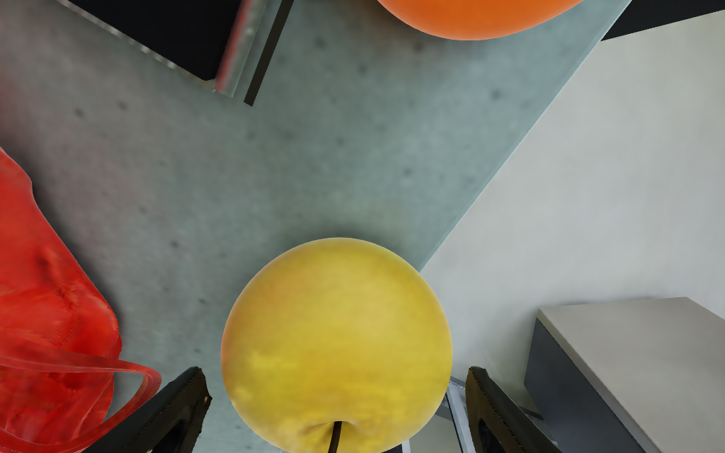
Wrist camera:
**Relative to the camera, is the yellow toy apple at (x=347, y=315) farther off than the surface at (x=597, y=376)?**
No.

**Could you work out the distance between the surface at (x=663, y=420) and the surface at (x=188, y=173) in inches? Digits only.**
44.2

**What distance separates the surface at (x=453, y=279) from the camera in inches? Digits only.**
42.1

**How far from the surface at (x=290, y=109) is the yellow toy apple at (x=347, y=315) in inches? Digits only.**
3.2

